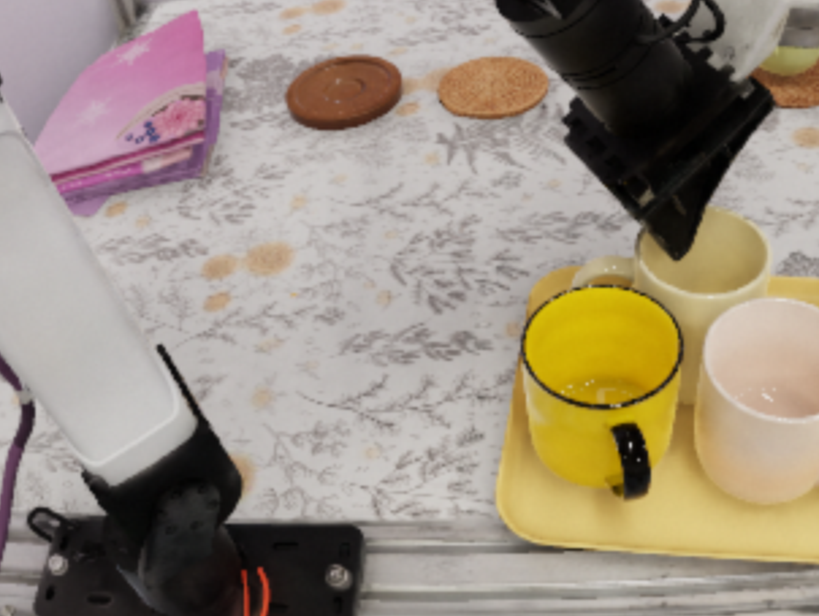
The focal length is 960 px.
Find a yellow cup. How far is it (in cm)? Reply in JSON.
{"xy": [633, 351], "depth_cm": 56.8}
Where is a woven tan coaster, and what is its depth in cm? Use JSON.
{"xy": [465, 88], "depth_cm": 84.7}
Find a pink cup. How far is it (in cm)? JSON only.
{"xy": [744, 413], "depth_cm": 46.8}
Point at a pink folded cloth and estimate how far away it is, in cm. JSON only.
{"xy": [104, 147], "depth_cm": 79.5}
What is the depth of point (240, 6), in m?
1.036
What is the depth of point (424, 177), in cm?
77.5
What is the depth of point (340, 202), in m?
0.767
